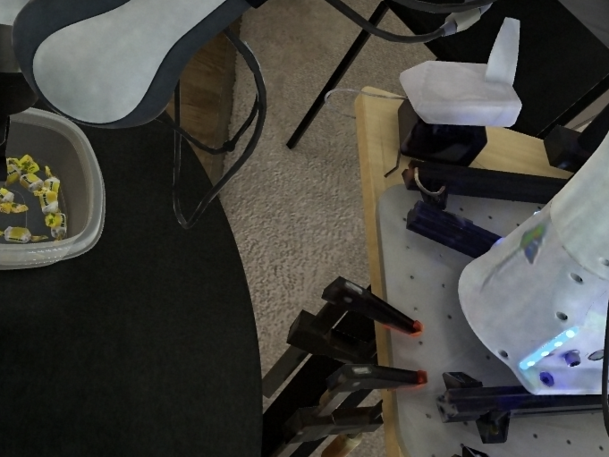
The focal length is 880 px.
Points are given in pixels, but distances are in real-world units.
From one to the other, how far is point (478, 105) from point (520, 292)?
0.25m

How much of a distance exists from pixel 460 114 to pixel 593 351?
0.30 m

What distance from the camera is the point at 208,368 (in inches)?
32.23

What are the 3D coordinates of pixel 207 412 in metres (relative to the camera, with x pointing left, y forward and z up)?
(0.086, 0.791, -0.163)

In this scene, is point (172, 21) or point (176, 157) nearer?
point (172, 21)

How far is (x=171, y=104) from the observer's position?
2097 millimetres

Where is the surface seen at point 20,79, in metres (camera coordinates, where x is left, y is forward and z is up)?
(0.211, 0.651, 0.111)

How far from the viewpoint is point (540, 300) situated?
2.692ft

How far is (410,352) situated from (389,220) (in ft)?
0.55

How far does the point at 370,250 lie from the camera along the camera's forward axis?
973 millimetres

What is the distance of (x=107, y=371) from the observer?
77.6cm

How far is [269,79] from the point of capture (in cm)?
230.3

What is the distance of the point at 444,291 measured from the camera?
0.94 m

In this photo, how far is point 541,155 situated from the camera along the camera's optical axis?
1.19 meters

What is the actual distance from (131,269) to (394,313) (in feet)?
0.85

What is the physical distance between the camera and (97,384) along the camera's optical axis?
76.5 cm

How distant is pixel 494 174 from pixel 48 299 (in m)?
0.55

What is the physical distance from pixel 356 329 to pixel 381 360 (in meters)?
0.27

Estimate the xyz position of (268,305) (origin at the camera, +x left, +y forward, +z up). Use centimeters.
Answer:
(7.5, 185.5, -16.1)

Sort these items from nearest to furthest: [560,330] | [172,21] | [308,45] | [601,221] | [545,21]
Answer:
[172,21]
[601,221]
[560,330]
[545,21]
[308,45]

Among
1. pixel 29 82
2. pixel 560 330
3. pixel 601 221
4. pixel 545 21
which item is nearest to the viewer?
pixel 29 82
